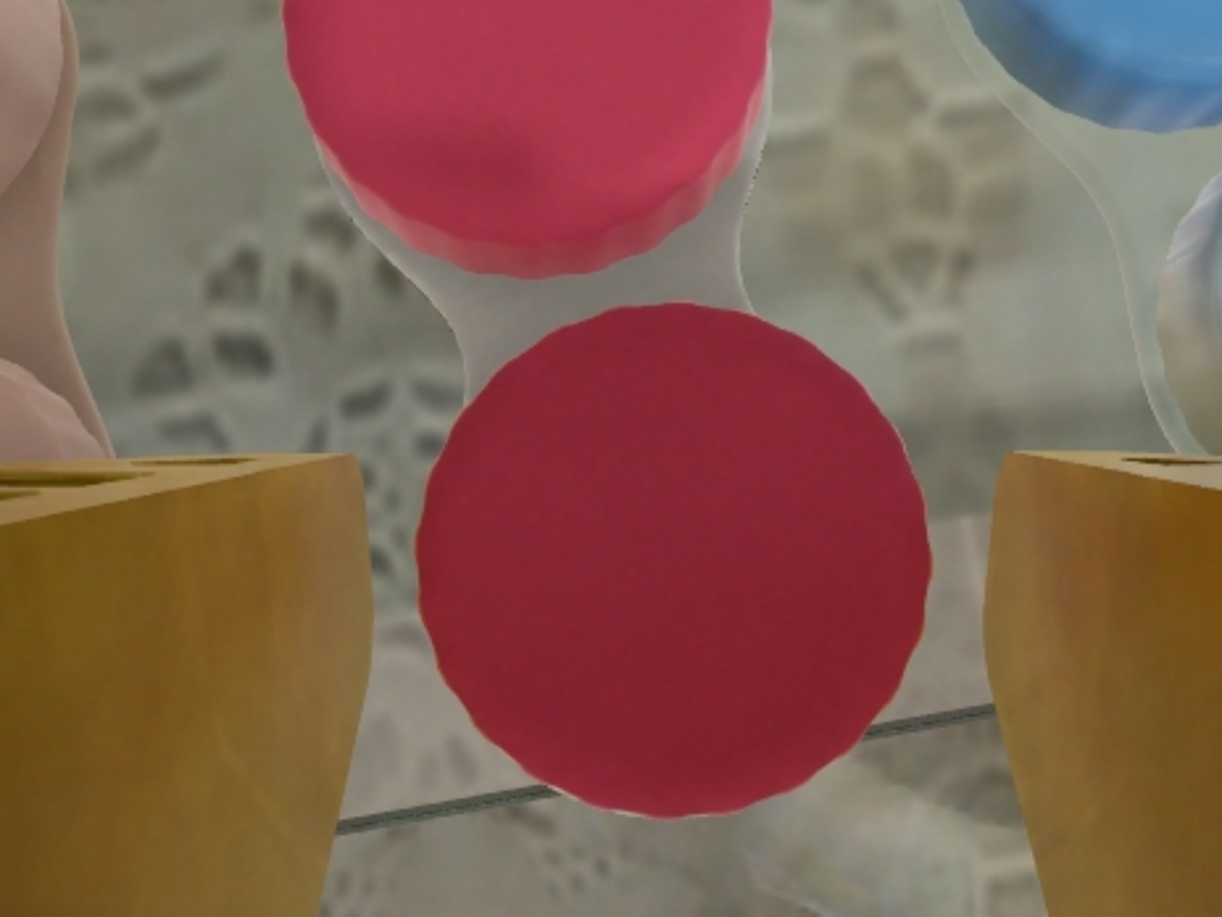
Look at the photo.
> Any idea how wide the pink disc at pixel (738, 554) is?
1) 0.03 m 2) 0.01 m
1
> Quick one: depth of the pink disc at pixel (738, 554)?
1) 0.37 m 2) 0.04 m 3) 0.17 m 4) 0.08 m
4
